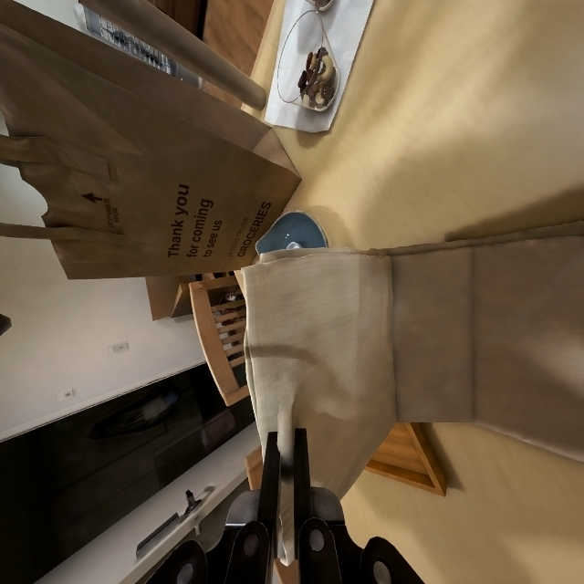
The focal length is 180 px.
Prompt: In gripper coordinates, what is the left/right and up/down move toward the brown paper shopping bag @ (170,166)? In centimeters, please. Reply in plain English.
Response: Aligning the claw with the brown paper shopping bag @ (170,166) in gripper coordinates takes 16.5cm to the left and 23.3cm up.

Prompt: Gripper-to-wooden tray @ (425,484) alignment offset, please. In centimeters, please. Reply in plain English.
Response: About 19.2cm to the right and 20.7cm down.

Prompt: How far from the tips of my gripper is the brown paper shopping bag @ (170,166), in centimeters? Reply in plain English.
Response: About 34.0cm from the brown paper shopping bag @ (170,166).

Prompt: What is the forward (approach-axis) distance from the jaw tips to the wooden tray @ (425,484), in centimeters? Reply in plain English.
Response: The wooden tray @ (425,484) is 12.1cm ahead.

